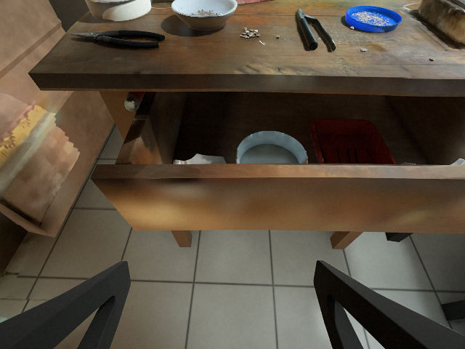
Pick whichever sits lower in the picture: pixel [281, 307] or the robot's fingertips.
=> Pixel [281, 307].
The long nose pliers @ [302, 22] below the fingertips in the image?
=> No.
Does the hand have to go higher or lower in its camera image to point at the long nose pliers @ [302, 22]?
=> Up.
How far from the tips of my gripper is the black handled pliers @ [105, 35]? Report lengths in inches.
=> 14.9 in.
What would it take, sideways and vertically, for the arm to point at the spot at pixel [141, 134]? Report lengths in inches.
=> Left: 4.3 in, then up: 1.1 in.
